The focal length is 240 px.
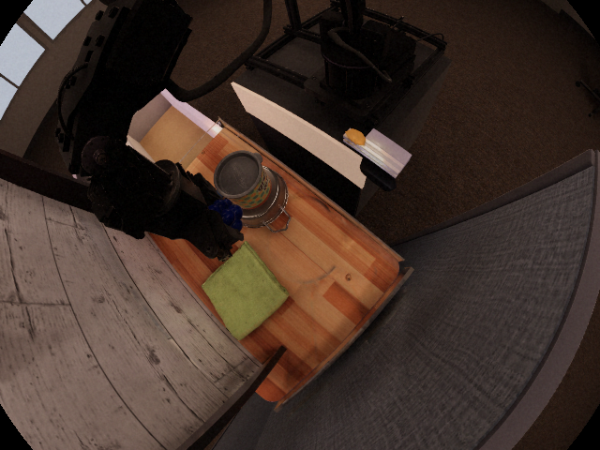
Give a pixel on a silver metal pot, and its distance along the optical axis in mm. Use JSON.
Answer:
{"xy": [257, 219], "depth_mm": 337}

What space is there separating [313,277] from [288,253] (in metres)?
0.050

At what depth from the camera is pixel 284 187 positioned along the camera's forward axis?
35.8 cm

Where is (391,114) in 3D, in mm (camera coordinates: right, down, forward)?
(178, -215, 413)

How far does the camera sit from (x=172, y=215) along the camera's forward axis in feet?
0.534

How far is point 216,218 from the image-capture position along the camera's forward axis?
7.59 inches

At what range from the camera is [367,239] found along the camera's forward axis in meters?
0.329

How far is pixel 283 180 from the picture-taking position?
0.366 m

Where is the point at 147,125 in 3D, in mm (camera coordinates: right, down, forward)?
(-439, -288, 556)

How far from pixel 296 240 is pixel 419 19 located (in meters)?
1.812

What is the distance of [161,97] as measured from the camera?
1.742 ft

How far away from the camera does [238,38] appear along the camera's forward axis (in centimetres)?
123.3

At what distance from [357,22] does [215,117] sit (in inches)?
40.66

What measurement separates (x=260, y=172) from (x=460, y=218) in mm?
288

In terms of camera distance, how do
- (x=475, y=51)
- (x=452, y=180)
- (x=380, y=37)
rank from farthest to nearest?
(x=475, y=51)
(x=452, y=180)
(x=380, y=37)

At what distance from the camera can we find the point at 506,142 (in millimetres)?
824

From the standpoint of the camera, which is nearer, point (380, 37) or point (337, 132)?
point (380, 37)

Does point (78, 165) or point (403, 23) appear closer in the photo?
point (78, 165)

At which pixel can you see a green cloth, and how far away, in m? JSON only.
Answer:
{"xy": [249, 285], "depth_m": 0.329}
